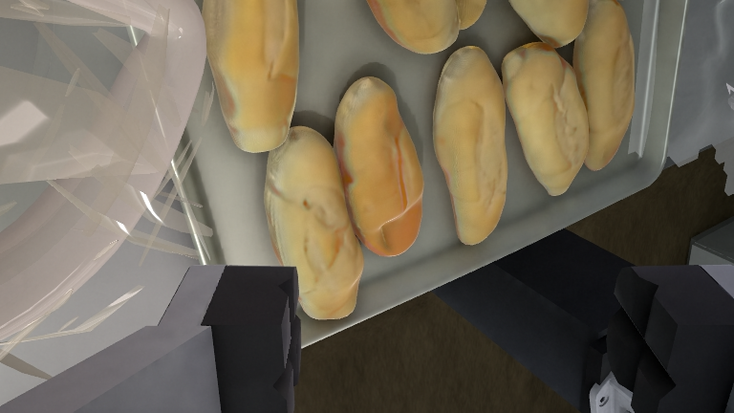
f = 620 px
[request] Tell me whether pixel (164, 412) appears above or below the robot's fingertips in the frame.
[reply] below
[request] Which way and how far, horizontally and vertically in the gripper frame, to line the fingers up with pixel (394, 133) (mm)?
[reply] right by 5 mm and down by 73 mm
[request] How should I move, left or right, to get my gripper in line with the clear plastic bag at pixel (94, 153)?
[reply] left
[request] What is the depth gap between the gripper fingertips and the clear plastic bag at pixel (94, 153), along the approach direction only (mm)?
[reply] about 67 mm
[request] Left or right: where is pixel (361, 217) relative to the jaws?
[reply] left
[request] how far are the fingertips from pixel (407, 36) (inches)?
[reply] about 12.9 in
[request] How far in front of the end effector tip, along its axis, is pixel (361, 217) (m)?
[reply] about 0.311 m
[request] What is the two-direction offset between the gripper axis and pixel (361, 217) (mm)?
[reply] left by 17 mm and down by 129 mm
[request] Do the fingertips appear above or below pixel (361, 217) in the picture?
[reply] below
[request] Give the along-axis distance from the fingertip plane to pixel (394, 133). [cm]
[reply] about 32.6 cm
